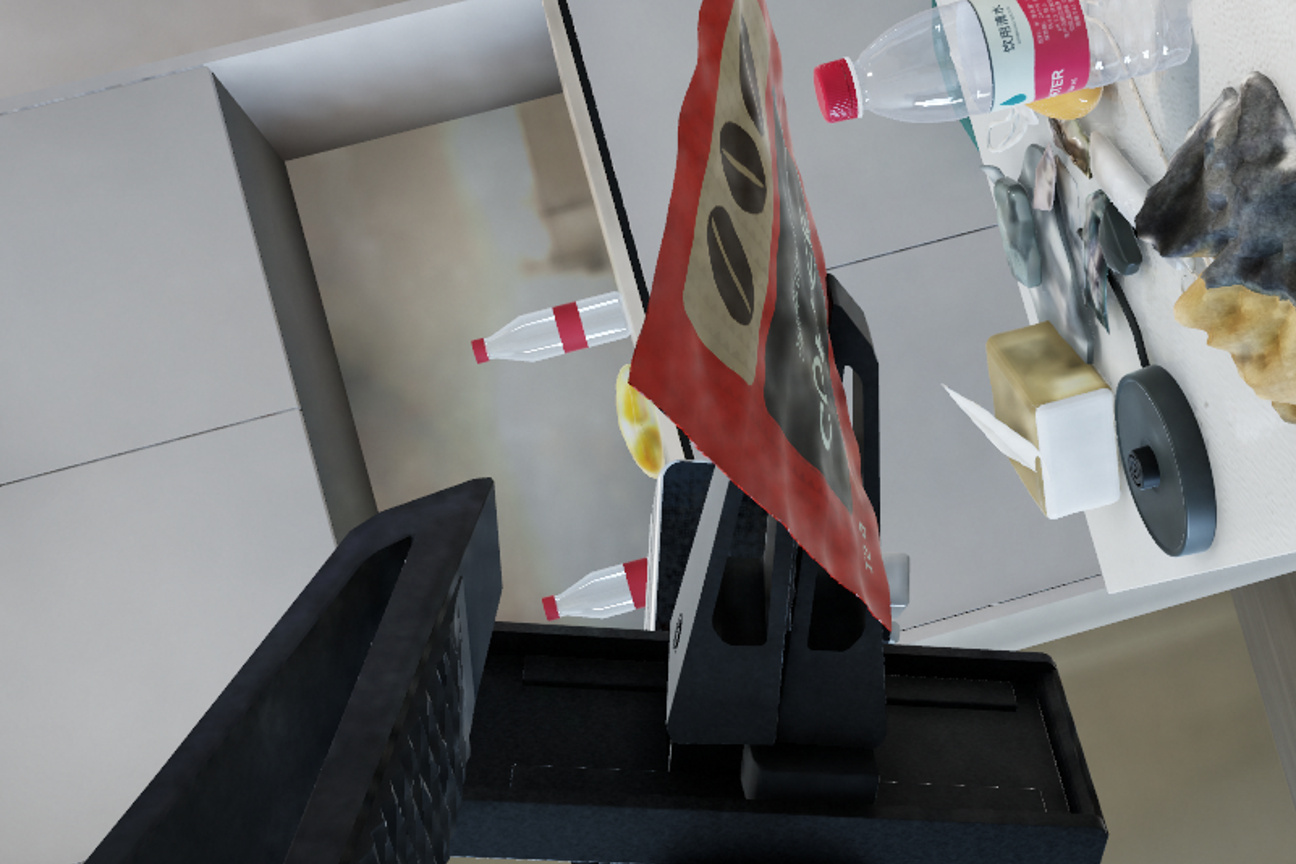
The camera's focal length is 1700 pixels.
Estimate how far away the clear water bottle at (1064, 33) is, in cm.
91.4
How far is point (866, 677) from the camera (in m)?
0.256
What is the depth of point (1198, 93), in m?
0.949
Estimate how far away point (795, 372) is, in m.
0.193
